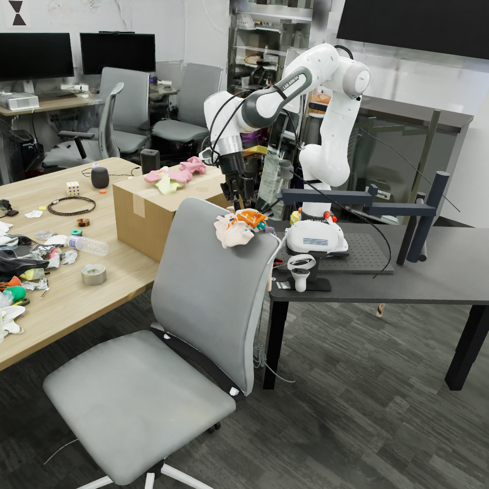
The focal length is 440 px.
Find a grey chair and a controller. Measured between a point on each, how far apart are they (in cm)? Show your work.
Grey chair: at (108, 410), depth ≈ 132.8 cm
Controller: at (299, 273), depth ≈ 154.1 cm
Gap across the image ≈ 72.0 cm
Depth gap = 154.1 − 132.8 = 21.3 cm
Distance = √(gap across the image² + depth gap²) = √(72.0² + 21.3²) = 75.1 cm
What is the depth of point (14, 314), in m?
1.425
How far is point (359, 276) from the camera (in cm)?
171.1
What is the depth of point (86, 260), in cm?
175.8
